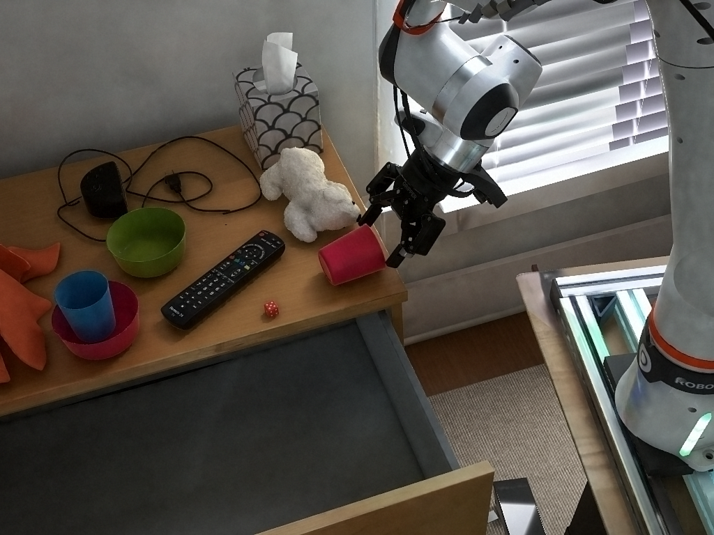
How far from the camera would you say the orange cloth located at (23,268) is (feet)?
4.3ft
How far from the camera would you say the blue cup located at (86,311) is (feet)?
3.9ft
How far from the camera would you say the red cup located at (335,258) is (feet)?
4.2ft
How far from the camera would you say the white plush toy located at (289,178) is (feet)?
4.5ft
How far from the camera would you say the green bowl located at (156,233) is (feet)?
4.6ft
